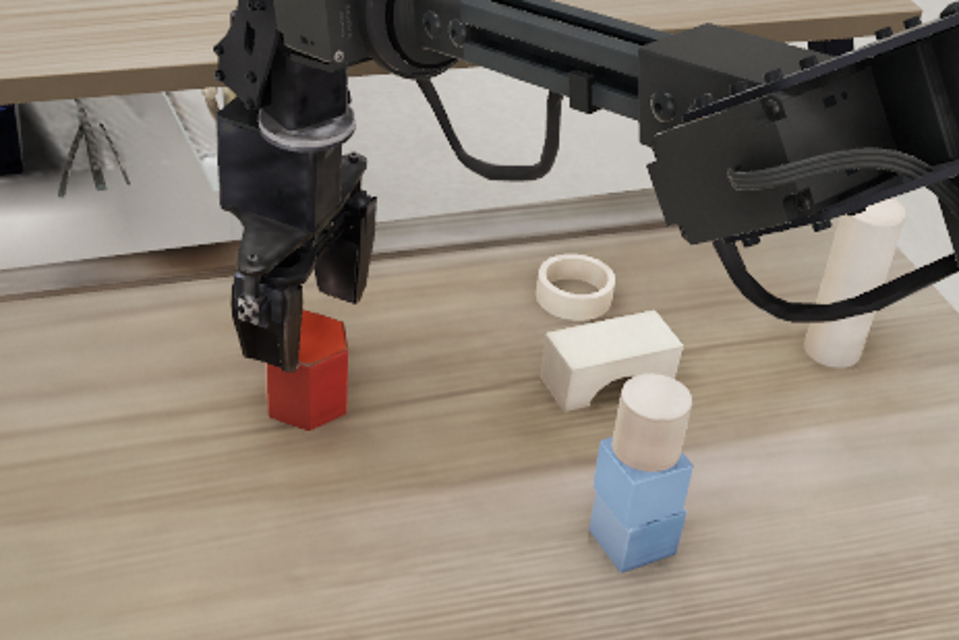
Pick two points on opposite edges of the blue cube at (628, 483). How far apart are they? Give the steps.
Physical size ≈ 4.0 cm
Endpoints: (594, 477), (687, 496)
Size in pixels = sqrt((687 - 594)^2 + (496 - 477)^2) = 95 px
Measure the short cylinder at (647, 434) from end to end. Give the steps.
Physical size ≈ 4.0 cm
Endpoints: (640, 469), (661, 375)
Size in pixels = sqrt((661 - 640)^2 + (469 - 375)^2) = 96 px
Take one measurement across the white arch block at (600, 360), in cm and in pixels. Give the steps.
Physical size ≈ 7.0 cm
Endpoints: (540, 376), (679, 341)
Size in pixels = sqrt((679 - 540)^2 + (376 - 341)^2) = 143 px
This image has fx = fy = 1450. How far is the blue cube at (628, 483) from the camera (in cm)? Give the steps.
Distance = focal length * physical size / size in pixels = 1450 * 4.0 / 95 = 61.1 cm
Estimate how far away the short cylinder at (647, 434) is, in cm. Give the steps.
Distance = focal length * physical size / size in pixels = 1450 * 4.0 / 96 = 60.4 cm
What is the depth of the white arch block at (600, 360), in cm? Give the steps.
Distance = focal length * physical size / size in pixels = 1450 * 7.0 / 143 = 71.0 cm
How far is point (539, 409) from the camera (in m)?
0.70
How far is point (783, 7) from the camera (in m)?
0.77
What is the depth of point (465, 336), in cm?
74.3
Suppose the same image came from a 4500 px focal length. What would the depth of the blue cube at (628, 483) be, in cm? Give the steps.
Distance = focal length * physical size / size in pixels = 4500 * 4.0 / 95 = 189.5 cm
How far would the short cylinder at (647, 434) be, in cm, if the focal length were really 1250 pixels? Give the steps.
Distance = focal length * physical size / size in pixels = 1250 * 4.0 / 96 = 52.1 cm
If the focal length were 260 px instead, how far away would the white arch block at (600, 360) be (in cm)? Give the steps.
Distance = focal length * physical size / size in pixels = 260 * 7.0 / 143 = 12.7 cm
